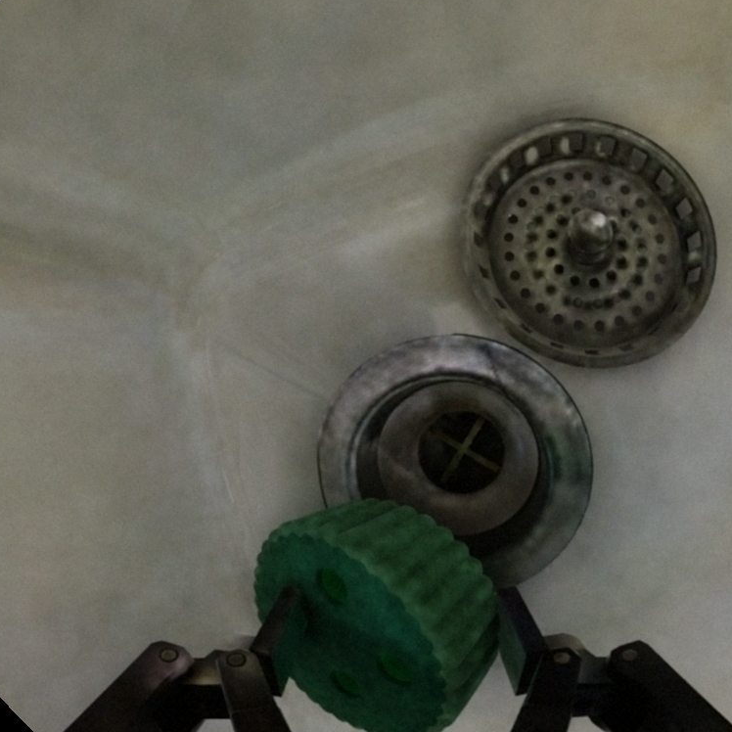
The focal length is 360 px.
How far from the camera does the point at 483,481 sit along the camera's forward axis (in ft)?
0.611

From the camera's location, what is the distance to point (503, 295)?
0.116 m

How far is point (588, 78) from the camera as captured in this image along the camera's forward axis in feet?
0.281

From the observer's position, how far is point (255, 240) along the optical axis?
0.154 m

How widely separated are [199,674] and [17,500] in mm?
92

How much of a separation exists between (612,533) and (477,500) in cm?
7.3

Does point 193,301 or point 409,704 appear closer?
point 409,704

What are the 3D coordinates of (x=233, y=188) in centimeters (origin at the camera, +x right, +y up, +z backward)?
(-5.5, 7.1, -12.9)

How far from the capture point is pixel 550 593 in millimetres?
121

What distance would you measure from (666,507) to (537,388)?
0.078 metres

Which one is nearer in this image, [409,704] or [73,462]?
[409,704]

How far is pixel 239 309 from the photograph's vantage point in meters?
0.168

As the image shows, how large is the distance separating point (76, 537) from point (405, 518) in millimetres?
133

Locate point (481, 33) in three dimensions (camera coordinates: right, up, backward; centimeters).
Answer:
(3.2, 9.9, -7.2)

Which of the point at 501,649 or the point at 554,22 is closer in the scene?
the point at 554,22

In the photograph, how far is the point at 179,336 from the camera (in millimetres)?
173

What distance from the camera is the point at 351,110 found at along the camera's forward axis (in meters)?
0.102
